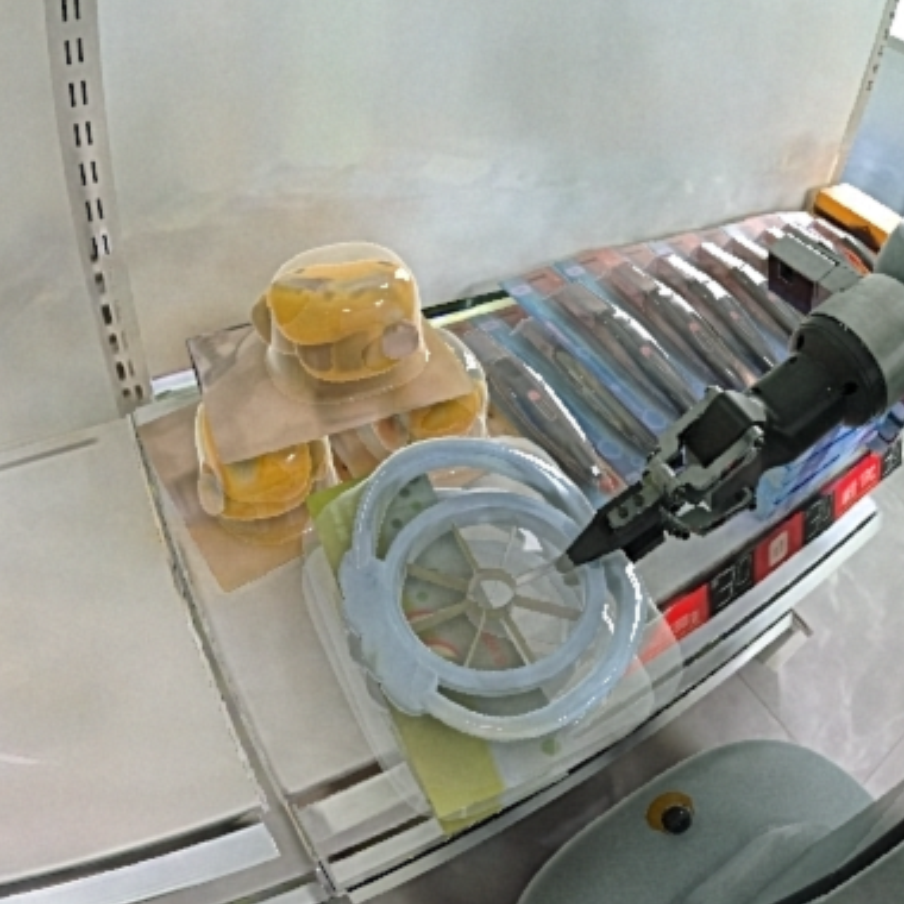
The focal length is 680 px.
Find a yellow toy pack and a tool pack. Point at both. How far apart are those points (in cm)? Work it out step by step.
Yellow toy pack: at (346, 315), depth ≈ 36.9 cm
Tool pack: at (648, 398), depth ≈ 48.8 cm
Offset in the image plane ≈ 20.9 cm
Depth offset = 48.8 - 36.9 = 11.9 cm
Distance = sqrt(offset in the image plane^2 + depth offset^2) = sqrt(20.9^2 + 11.9^2) = 24.1 cm
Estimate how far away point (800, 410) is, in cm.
32.3
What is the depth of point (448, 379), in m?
0.420
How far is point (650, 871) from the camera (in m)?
0.625
